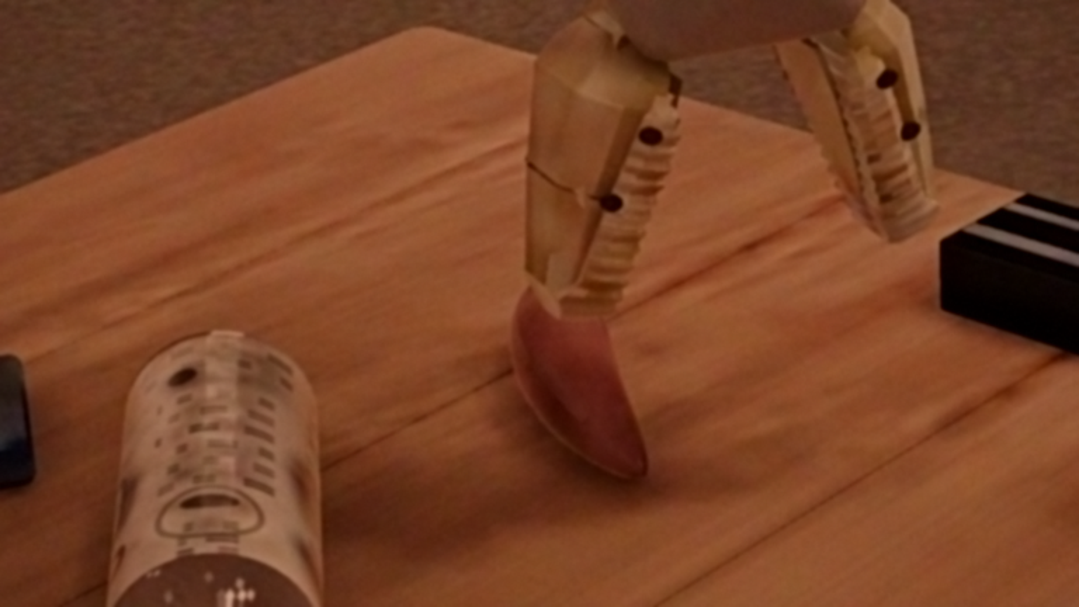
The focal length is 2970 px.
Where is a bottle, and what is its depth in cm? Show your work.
Location: (226, 450)
Endpoints: (119, 469), (318, 469)
Span in the image = 318 - 119 = 199 px
Physical span ~ 6.3 cm
Distance from the camera = focal length * physical span / span in the image = 2970 * 6.3 / 199 = 94.0 cm
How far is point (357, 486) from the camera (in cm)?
103.0
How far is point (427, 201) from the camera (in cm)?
125.1
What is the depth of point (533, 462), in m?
1.037
